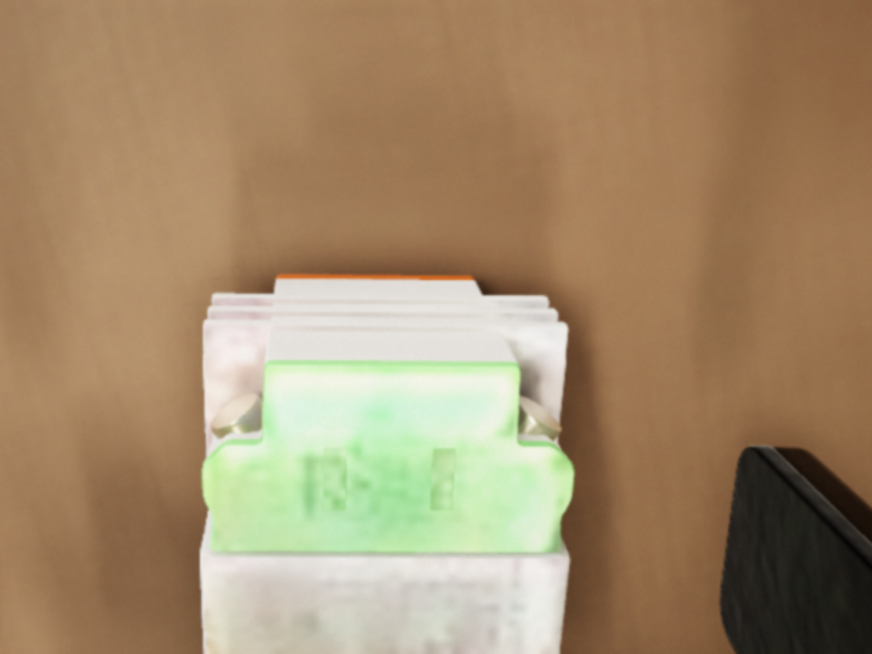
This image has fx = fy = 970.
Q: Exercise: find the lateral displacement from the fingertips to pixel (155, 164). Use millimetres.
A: 23 left
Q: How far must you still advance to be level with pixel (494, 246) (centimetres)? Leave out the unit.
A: 1.4
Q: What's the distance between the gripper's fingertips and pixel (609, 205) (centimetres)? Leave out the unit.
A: 4.6
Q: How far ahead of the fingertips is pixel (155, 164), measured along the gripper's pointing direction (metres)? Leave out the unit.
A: 0.014
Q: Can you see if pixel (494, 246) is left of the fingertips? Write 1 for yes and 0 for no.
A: 0
